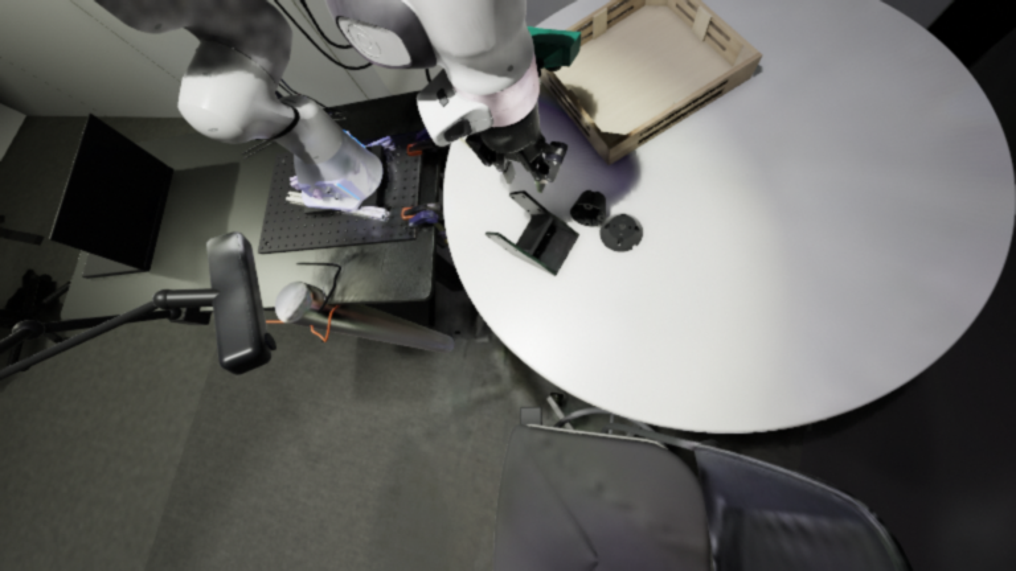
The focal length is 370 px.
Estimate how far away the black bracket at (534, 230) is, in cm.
65.1
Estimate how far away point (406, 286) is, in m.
0.872
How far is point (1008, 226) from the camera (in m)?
0.530
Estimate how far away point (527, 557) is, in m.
0.815
